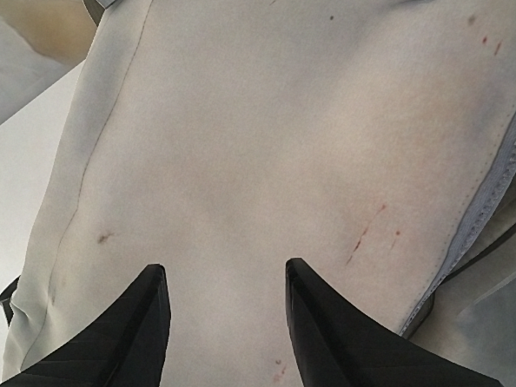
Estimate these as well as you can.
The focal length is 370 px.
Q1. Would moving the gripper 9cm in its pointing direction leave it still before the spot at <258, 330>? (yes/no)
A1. no

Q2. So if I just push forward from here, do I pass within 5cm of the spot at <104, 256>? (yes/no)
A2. no

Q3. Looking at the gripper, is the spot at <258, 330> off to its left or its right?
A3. right

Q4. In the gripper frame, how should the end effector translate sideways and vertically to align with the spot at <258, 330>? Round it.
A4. right by 1in, down by 3in

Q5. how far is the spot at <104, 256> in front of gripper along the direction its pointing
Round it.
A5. 3in

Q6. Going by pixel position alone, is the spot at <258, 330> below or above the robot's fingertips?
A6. below

